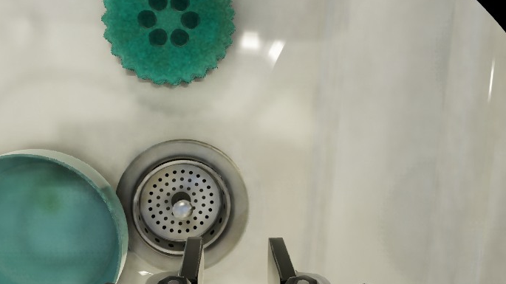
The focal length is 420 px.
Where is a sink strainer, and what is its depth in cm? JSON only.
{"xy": [171, 194], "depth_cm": 37.3}
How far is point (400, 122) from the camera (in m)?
0.242
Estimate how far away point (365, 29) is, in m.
0.301
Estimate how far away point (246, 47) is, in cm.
35.4
